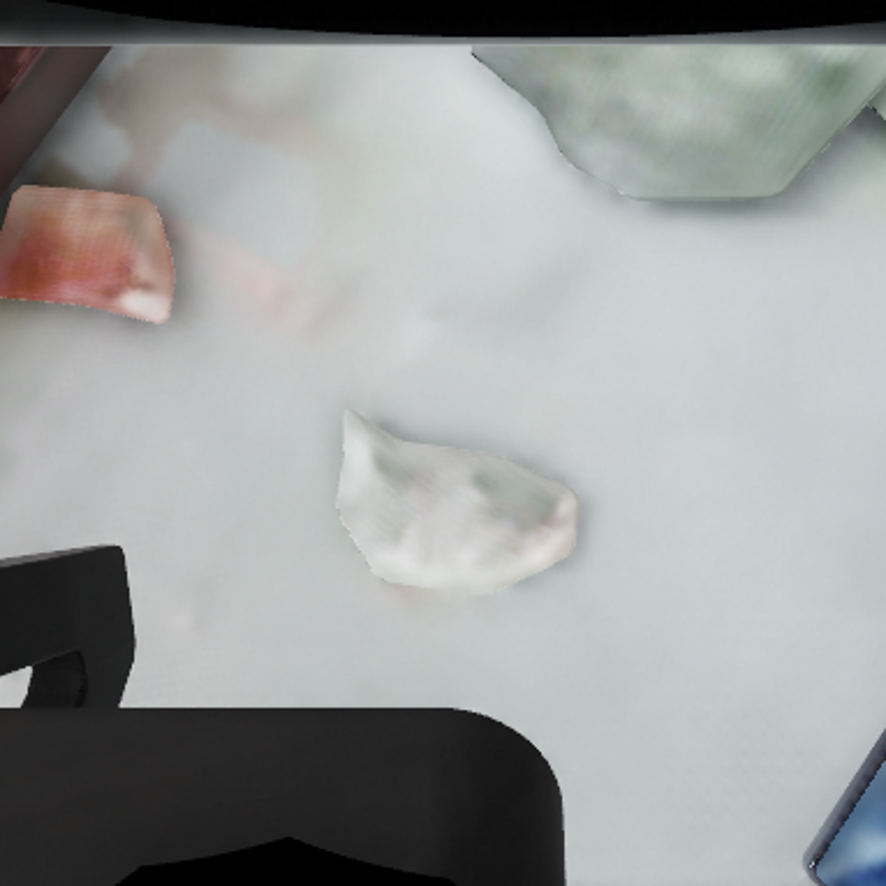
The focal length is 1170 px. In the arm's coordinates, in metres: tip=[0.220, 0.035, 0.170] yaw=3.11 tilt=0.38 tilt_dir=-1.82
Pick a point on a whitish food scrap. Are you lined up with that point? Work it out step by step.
Whitish food scrap: at (452, 523)
Going straight down, the gripper lands at: (476, 529)
Gap right in the image ≈ -0.005 m
Gap up in the image ≈ 0.001 m
Image right, in the arm's axes = (cos(yaw), sin(yaw)) = (cos(3.11), sin(3.11)) = (-1.000, 0.032)
Image up, in the arm's axes = (-sin(yaw), cos(yaw)) = (-0.032, -1.000)
Move = gap right × image right + gap up × image up = -0.005 × (-1.000, 0.032) + 0.001 × (-0.032, -1.000) = (0.005, -0.001) m
Goal = tip + move = (0.220, 0.035) + (0.005, -0.001) = (0.225, 0.034) m
Distance to move = √(0.005² + (-0.001)²) = 0.005 m
Lined up (within 0.02 m)? 0.005 < 0.02, so yes
